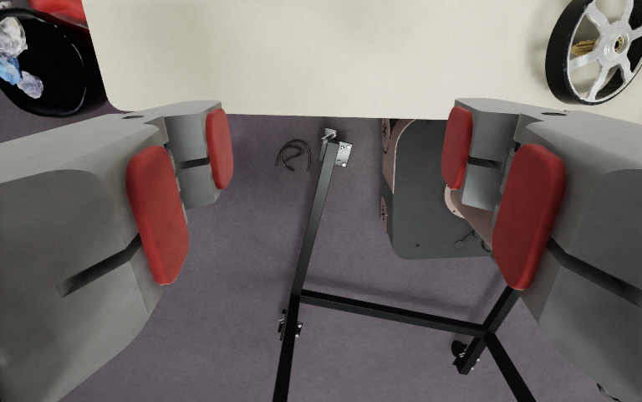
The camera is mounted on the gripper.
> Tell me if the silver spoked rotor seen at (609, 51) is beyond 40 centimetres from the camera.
nope
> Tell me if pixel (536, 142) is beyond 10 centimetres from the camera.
nope
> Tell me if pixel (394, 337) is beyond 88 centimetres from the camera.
yep
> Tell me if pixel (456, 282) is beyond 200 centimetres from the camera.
nope
